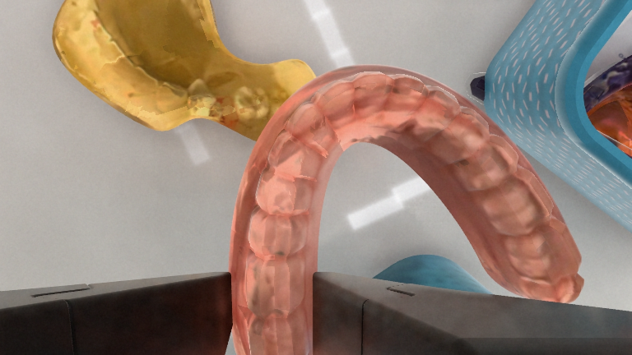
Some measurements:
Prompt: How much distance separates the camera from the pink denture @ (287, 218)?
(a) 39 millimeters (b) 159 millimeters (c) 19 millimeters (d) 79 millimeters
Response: (d)

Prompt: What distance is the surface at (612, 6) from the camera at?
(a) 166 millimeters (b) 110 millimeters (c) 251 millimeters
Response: (b)

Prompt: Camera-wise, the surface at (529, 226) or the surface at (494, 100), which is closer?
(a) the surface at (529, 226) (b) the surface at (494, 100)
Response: (a)

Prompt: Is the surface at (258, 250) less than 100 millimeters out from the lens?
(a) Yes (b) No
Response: (a)

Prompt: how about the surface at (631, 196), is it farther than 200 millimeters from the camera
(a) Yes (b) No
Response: (b)

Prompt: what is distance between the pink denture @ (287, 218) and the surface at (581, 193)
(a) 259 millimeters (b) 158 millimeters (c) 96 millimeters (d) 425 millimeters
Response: (b)

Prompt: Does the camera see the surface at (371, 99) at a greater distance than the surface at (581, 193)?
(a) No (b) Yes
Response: (a)

